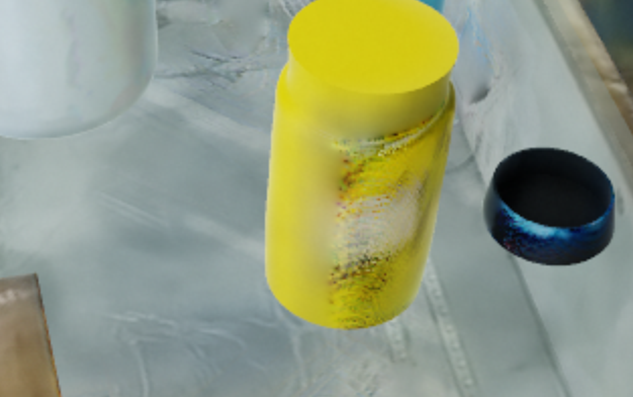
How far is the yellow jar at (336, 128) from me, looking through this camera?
44.0 centimeters
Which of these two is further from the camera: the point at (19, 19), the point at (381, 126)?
The point at (19, 19)
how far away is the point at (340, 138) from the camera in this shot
44.1 centimeters
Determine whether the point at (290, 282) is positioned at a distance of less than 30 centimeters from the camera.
No
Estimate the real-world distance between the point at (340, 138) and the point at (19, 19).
14.7 centimeters
